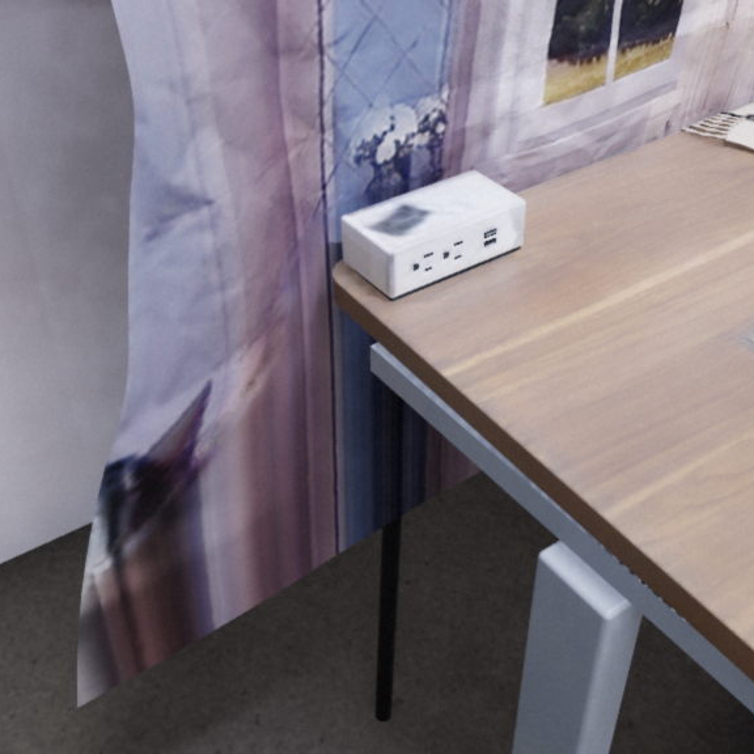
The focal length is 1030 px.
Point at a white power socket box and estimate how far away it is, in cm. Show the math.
Position in the image: (454, 238)
Edges: (348, 265), (526, 202)
Span in the image = sqrt((526 - 348)**2 + (265 - 202)**2) = 189 px
True span ~ 15.5 cm
Depth = focal length * true span / span in the image = 1030 * 15.5 / 189 = 84.5 cm
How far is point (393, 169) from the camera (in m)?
0.870
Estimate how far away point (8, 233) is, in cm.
140.9
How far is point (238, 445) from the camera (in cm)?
88.7
